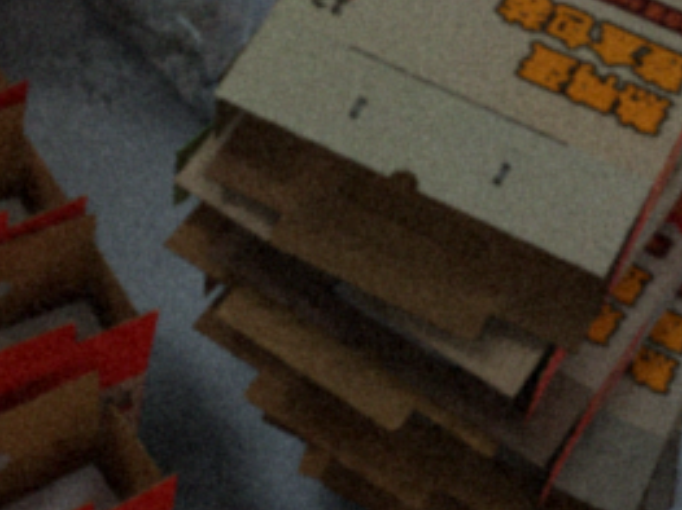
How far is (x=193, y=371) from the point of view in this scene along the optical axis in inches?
66.90

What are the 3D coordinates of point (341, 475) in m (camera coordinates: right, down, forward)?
(0.000, 0.165, 1.571)

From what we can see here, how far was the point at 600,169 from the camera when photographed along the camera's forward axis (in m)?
1.328

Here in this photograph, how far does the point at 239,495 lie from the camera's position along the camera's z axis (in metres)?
1.638

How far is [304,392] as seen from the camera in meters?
1.513

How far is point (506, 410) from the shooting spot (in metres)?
1.421

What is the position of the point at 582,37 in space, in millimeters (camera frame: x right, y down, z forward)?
(161, -146, 1386)

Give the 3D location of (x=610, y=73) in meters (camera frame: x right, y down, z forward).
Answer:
(0.178, -0.120, 1.371)

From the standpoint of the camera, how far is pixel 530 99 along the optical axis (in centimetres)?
135.3

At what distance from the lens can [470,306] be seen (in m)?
1.366

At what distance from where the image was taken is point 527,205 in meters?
1.308

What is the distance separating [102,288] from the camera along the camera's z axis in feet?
4.720
